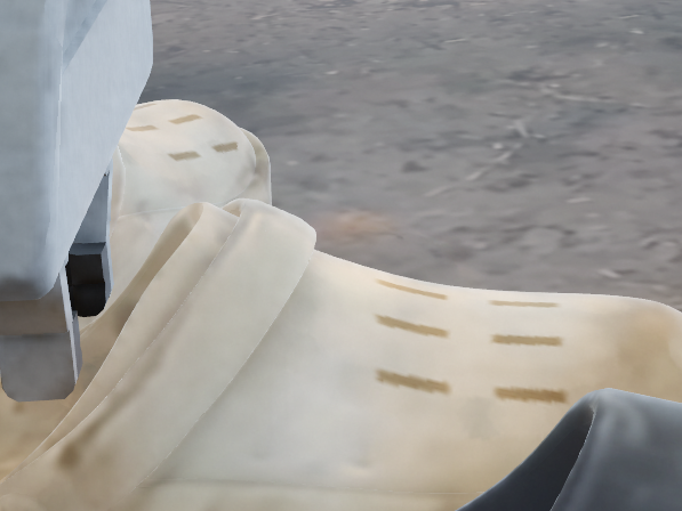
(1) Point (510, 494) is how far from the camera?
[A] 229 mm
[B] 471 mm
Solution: [B]
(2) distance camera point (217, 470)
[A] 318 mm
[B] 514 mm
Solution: [B]
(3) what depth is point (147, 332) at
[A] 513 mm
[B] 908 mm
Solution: [A]
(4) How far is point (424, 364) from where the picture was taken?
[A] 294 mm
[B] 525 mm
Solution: [B]
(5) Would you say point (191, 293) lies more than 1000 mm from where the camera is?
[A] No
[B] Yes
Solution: [A]
